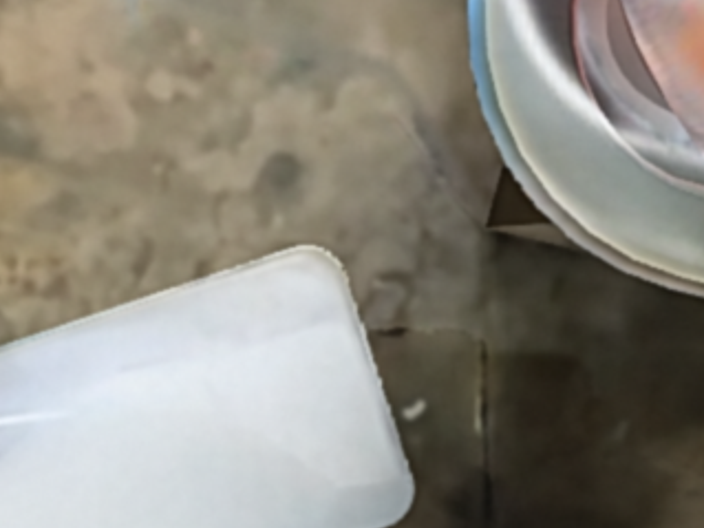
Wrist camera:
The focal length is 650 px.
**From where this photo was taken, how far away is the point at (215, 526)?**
0.263 m

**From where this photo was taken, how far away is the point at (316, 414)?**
0.265 m

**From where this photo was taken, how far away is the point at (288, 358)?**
0.263 m

